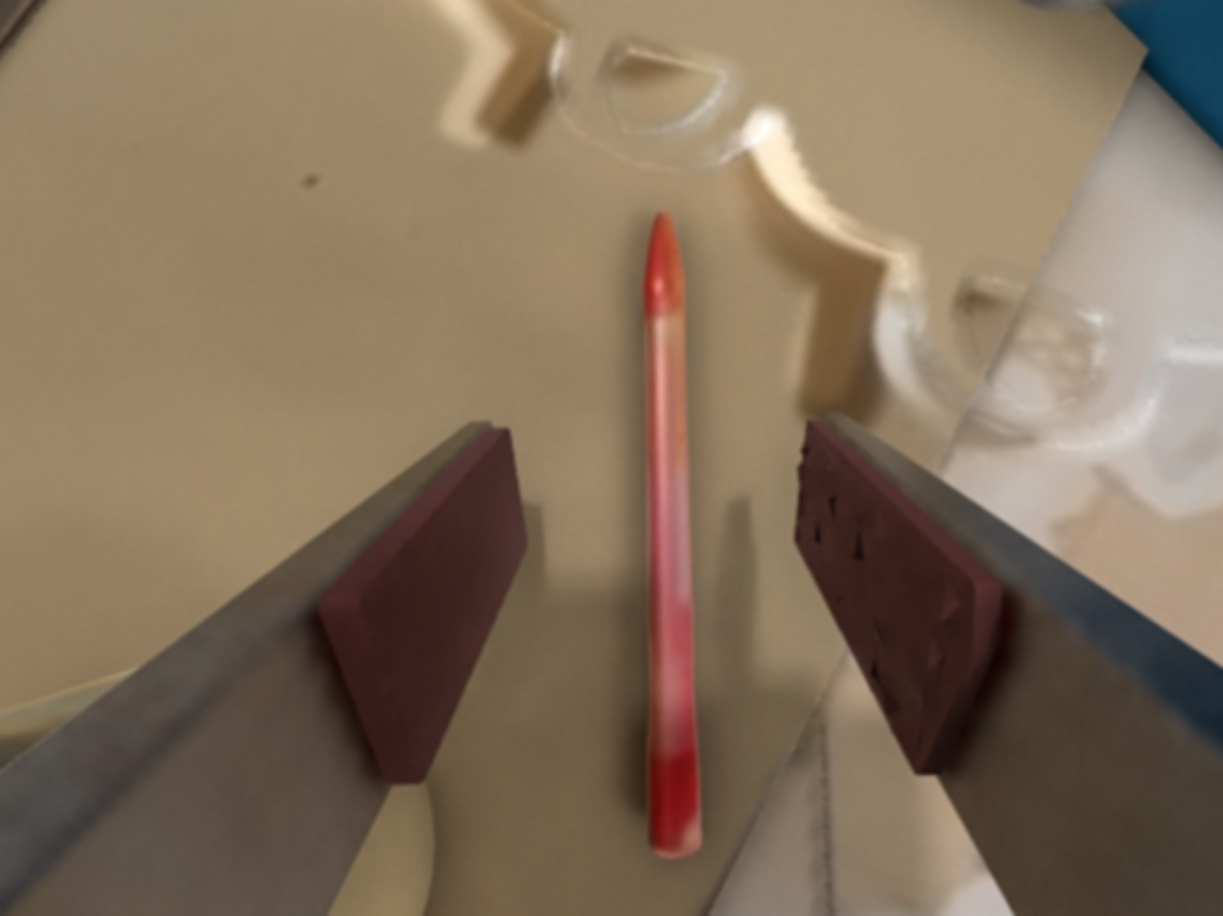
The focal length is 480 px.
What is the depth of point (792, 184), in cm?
12.9
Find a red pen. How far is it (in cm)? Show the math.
Location: (666, 754)
Opposite edges: (668, 211), (673, 858)
Size in the image = sqrt((673 - 668)^2 + (858 - 211)^2) = 647 px
True size: about 14.7 cm
Distance = focal length * true size / size in the image = 480 * 14.7 / 647 = 10.9 cm
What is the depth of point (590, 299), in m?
0.13
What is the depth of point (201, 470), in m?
0.12
